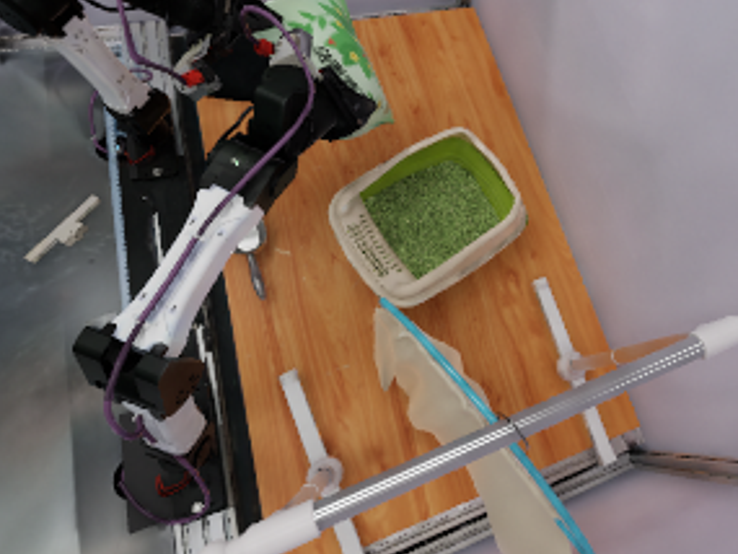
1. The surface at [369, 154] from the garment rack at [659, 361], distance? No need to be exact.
82 centimetres.
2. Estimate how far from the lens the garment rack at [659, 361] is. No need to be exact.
51 centimetres.
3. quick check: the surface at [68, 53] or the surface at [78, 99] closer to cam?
The surface at [68, 53].
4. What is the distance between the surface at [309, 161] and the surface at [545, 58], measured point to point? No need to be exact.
56 centimetres.
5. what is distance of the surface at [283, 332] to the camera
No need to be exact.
109 centimetres.
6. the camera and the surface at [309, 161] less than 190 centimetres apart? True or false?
True.
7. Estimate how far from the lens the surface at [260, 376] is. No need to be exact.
107 centimetres.
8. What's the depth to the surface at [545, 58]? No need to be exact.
98 centimetres.
